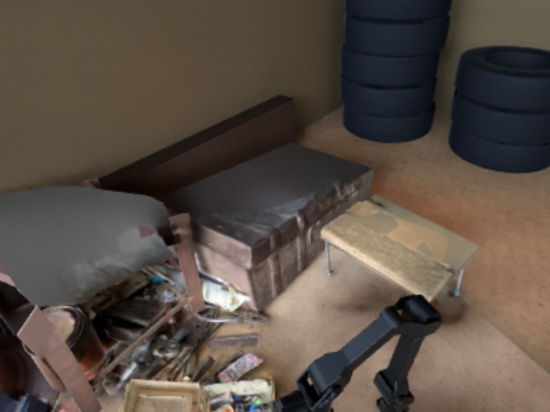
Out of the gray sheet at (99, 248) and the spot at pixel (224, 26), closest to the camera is the gray sheet at (99, 248).
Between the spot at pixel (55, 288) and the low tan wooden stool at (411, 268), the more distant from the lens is the low tan wooden stool at (411, 268).
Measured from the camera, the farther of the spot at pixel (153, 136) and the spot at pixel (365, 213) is the spot at pixel (153, 136).
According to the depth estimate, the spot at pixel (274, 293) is 141 cm from the camera.
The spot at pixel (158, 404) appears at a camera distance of 101 cm.
